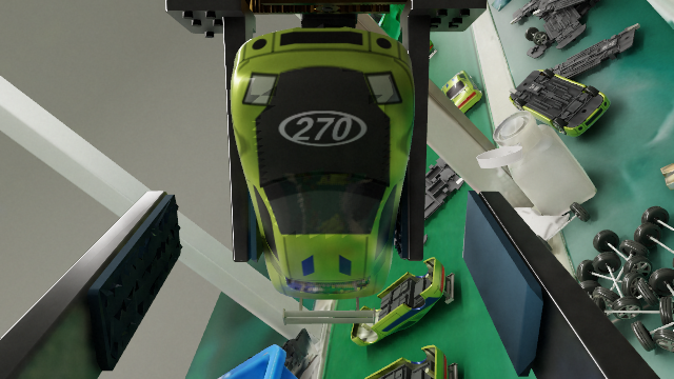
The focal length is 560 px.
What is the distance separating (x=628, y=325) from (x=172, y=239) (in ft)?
1.263

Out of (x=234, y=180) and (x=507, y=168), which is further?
(x=507, y=168)

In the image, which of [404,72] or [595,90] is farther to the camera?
[595,90]

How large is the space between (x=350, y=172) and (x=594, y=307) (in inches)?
3.61

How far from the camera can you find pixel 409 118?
16.2cm

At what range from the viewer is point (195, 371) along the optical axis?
102.8 centimetres

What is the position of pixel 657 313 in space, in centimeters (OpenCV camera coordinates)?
(23.4, 9.0, 40.6)

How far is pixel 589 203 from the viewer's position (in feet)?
1.756

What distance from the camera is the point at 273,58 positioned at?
0.153 m

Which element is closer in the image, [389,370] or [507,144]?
[507,144]

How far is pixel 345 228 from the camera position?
0.185 metres

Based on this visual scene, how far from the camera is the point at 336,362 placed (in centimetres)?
70.2

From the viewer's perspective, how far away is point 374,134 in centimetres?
16.4

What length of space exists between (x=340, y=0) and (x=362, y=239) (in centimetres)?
9.3

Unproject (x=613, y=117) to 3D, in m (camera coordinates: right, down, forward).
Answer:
(0.295, -0.077, 0.594)

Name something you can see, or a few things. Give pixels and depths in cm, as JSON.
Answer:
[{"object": "green car shell", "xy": [395, 300], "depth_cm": 63.8}, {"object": "green toy car", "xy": [328, 201], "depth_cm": 18.0}, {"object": "white bottle", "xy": [547, 160], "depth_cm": 51.7}, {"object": "dark grey chassis", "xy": [556, 28], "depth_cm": 80.8}]

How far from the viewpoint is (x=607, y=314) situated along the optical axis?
424 mm
